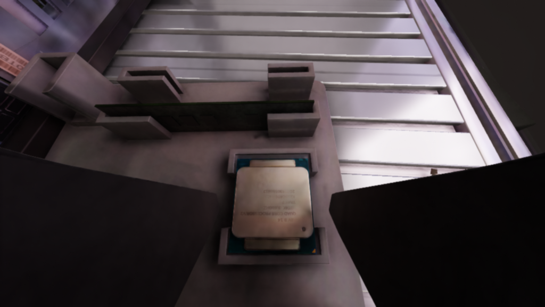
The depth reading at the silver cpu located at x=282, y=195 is nine centimetres.
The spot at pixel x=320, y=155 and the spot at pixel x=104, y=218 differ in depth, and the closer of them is the spot at pixel x=104, y=218.
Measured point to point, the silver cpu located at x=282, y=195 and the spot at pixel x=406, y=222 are six centimetres apart.
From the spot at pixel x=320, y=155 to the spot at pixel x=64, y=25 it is twenty-five centimetres.
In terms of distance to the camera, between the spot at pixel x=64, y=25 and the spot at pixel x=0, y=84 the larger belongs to the spot at pixel x=64, y=25.
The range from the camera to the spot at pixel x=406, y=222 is four centimetres.
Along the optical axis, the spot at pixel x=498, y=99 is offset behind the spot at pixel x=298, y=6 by fifty-two centimetres.
